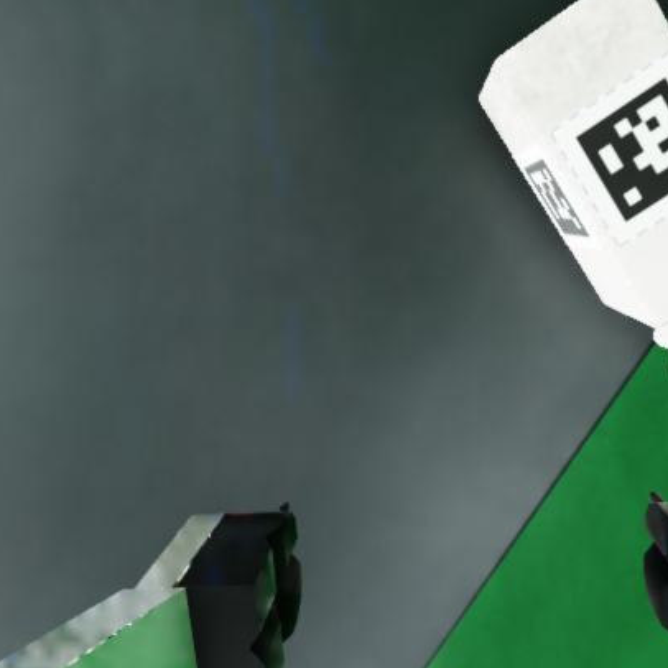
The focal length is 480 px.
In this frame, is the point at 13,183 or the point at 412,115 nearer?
the point at 412,115

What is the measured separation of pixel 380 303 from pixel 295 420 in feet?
0.137

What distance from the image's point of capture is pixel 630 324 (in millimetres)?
118

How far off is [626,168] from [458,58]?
0.052 m

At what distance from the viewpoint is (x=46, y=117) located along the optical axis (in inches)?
5.31

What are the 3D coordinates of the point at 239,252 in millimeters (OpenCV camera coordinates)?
(-24, -22, 134)

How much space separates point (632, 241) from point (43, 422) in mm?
162

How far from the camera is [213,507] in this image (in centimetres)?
15.4

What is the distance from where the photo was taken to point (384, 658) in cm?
15.6

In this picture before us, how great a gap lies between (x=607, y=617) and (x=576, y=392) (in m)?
0.451

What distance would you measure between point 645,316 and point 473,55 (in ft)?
0.244

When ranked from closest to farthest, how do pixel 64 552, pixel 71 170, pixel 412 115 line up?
pixel 412 115 < pixel 71 170 < pixel 64 552

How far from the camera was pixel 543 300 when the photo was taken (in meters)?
0.121

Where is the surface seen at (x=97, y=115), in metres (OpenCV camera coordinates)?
(-0.059, -0.056, 0.132)

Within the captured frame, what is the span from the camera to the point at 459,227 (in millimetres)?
121

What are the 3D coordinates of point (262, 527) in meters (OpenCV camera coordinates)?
(-0.009, 0.027, 0.073)

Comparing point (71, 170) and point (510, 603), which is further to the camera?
point (510, 603)

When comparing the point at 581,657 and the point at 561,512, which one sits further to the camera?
the point at 561,512

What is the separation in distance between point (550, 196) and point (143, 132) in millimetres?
103

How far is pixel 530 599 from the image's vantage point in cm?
58.6

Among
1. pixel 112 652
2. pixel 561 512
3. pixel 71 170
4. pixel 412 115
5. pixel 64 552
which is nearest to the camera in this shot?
pixel 112 652

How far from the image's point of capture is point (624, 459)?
0.525m

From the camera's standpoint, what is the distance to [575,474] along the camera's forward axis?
2.012ft
